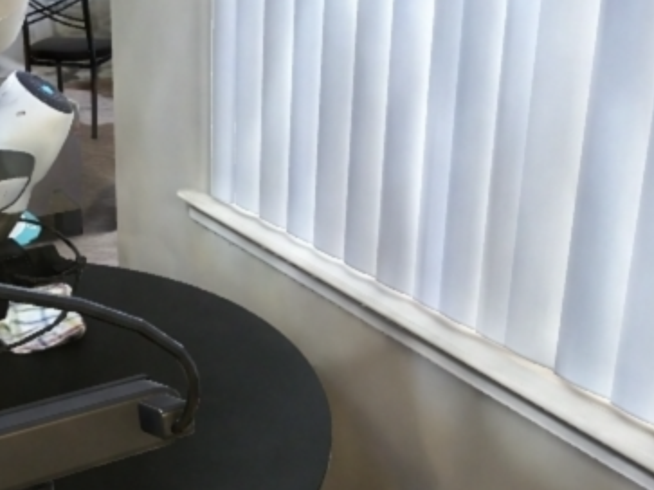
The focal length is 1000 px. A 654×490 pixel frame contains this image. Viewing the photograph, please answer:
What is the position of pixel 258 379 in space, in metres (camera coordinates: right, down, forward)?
(-0.101, 0.196, 1.479)

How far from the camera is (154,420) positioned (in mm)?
478

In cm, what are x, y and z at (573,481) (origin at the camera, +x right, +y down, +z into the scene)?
(28.8, 27.8, 123.3)

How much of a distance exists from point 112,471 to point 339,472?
19.50 inches

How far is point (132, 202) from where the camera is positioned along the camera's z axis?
208.9 centimetres

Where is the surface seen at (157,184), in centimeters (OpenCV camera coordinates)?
(-33.7, -12.0, 197.6)

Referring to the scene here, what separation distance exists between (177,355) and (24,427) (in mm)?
89

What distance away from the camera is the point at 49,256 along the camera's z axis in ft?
3.540

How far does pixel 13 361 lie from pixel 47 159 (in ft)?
1.932

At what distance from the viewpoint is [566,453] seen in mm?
1233

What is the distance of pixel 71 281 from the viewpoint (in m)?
1.761

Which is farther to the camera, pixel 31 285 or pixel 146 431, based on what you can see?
pixel 31 285

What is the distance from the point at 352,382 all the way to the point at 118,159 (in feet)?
2.715

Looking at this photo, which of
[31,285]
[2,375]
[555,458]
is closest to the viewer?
[31,285]

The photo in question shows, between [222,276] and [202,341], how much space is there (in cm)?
26.9

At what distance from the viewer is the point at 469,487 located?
138.8cm

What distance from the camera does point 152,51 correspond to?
1.888m

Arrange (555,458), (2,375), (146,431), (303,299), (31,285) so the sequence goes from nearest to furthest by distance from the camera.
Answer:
(146,431) < (31,285) < (555,458) < (2,375) < (303,299)

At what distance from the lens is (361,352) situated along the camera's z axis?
5.012 ft

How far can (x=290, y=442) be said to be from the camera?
4.366 feet

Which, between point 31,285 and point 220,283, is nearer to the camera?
point 31,285

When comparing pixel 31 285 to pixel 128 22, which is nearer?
pixel 31 285

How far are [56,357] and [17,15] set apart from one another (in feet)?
2.851
